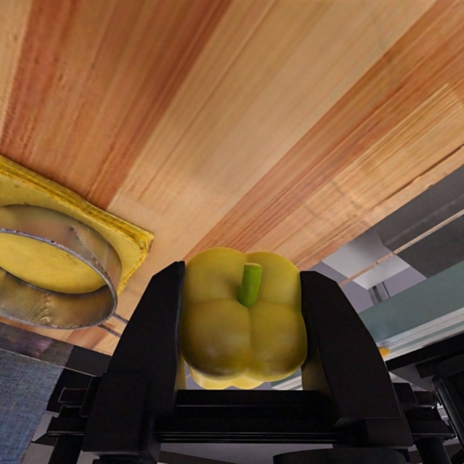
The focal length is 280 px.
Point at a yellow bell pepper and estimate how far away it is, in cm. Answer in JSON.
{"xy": [235, 292], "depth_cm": 9.5}
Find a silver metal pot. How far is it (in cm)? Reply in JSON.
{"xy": [36, 222], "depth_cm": 15.5}
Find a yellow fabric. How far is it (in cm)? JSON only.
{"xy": [128, 237], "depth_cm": 18.4}
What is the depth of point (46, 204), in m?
0.164
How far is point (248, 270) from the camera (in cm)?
8.5
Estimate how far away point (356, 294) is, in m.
1.119
